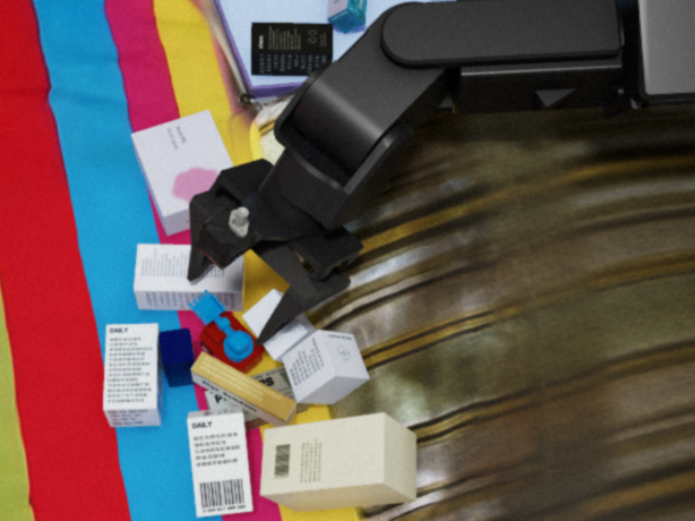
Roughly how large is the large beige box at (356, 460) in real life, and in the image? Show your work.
Physical size ≈ 10.9 cm
Edge pixels: (261, 469), (416, 455)
Size in pixels = sqrt((416 - 261)^2 + (469 - 455)^2) = 156 px
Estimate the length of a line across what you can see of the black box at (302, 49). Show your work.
Physical size ≈ 8.2 cm
Edge pixels: (251, 49), (332, 49)
Size in pixels = 332 - 251 = 81 px
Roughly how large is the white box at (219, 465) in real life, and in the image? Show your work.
Physical size ≈ 7.5 cm
Edge pixels: (214, 408), (224, 514)
Size in pixels = sqrt((224 - 214)^2 + (514 - 408)^2) = 106 px
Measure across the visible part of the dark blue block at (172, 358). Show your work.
Physical size ≈ 2.4 cm
Edge pixels: (161, 360), (194, 355)
Size in pixels = sqrt((194 - 161)^2 + (360 - 355)^2) = 33 px
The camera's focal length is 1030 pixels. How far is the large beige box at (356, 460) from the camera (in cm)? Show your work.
Distance from the camera = focal length * physical size / size in pixels = 1030 * 10.9 / 156 = 72.0 cm
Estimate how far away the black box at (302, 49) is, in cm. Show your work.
Distance from the camera = focal length * physical size / size in pixels = 1030 * 8.2 / 81 = 104.3 cm
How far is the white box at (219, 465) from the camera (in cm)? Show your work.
Distance from the camera = focal length * physical size / size in pixels = 1030 * 7.5 / 106 = 72.9 cm
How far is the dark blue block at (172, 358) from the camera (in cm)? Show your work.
Distance from the camera = focal length * physical size / size in pixels = 1030 * 2.4 / 33 = 74.9 cm
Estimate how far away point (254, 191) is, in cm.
71.1
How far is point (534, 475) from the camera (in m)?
0.692
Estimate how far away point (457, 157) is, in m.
0.794
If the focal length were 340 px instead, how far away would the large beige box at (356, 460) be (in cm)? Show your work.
Distance from the camera = focal length * physical size / size in pixels = 340 * 10.9 / 156 = 23.8 cm
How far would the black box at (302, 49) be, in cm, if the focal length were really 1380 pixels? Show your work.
Distance from the camera = focal length * physical size / size in pixels = 1380 * 8.2 / 81 = 139.7 cm
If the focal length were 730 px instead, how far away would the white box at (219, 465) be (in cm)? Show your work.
Distance from the camera = focal length * physical size / size in pixels = 730 * 7.5 / 106 = 51.7 cm
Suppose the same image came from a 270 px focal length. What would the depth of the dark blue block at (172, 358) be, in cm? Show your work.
Distance from the camera = focal length * physical size / size in pixels = 270 * 2.4 / 33 = 19.6 cm
